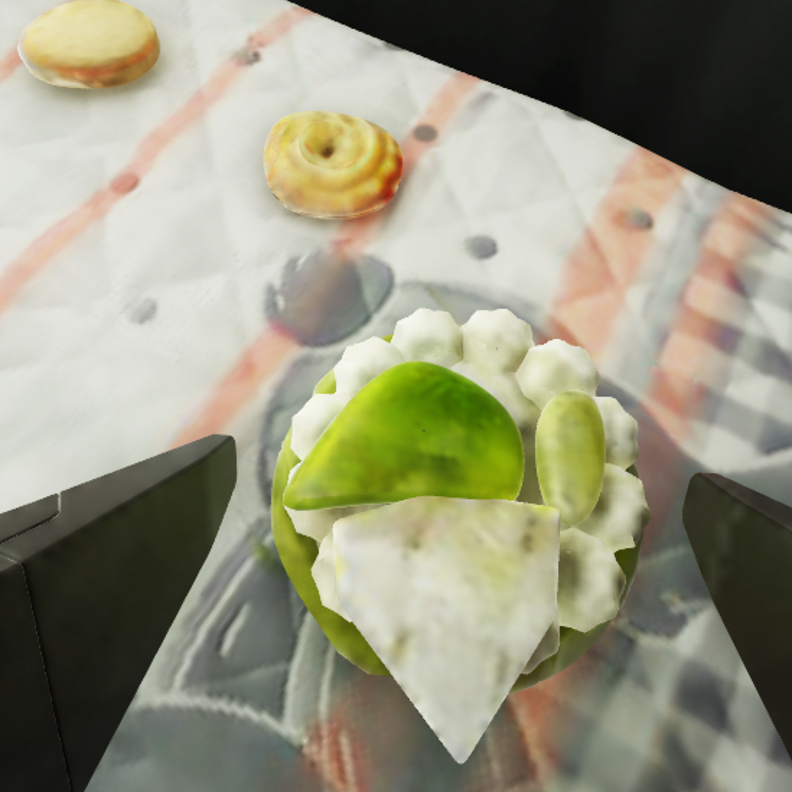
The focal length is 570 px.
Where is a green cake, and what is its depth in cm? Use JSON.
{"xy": [459, 456], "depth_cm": 8.0}
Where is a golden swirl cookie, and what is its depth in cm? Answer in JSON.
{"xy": [310, 178], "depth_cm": 16.2}
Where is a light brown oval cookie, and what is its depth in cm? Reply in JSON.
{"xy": [67, 46], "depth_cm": 18.1}
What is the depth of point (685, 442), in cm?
13.7
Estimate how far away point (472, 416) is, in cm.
8.4
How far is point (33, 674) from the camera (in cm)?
6.1
